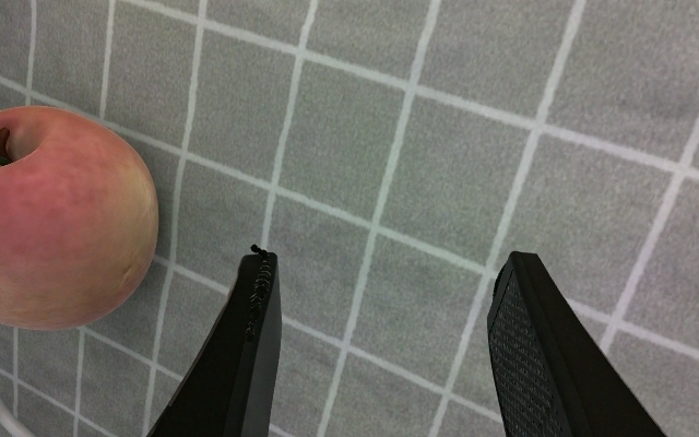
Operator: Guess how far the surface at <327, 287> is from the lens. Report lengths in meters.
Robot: I'd say 0.236m.
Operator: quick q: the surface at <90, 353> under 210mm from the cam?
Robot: No
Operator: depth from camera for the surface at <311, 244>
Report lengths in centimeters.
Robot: Roughly 23.3cm.
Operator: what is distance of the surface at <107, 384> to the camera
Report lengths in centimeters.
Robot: 29.6cm or so.
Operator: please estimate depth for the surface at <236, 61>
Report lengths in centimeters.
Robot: It's about 22.6cm away.
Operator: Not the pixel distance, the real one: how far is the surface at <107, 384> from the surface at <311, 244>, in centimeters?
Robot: About 13.0cm apart.
